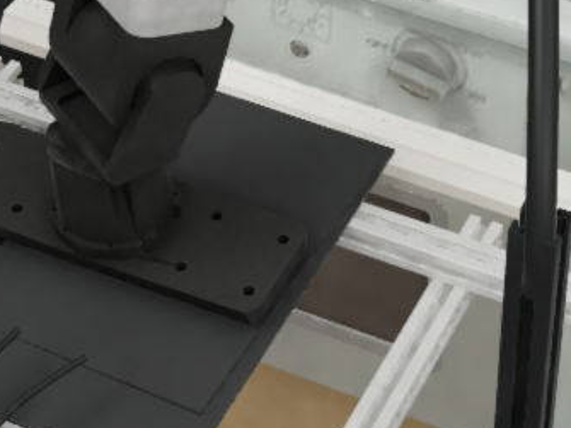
[request] Which has the larger distance to the camera, the oven knob near (411, 70) or pixel (121, 58)?
[reply] the oven knob near (411, 70)
[request] Give the depth of pixel (525, 231) relative to the camera. Measure in inches. No need to be exact.
[reply] 31 inches
[request] whether pixel (200, 19) is farther from the viewer than pixel (338, 261)
(yes/no)
[reply] no
[request] Camera distance of pixel (568, 423) in inches? No need to be exact.
[reply] 60 inches
[request] Camera distance of pixel (43, 87) in inches? No need to be exact.
[reply] 43 inches
[request] Pixel (334, 159) is how far from the camera in inches? No need to be exact.
[reply] 46 inches
[request] How far would I have to move to get from the oven knob near (411, 70) to pixel (338, 261) in a straight line in inches? No need to be exact.
[reply] 9 inches
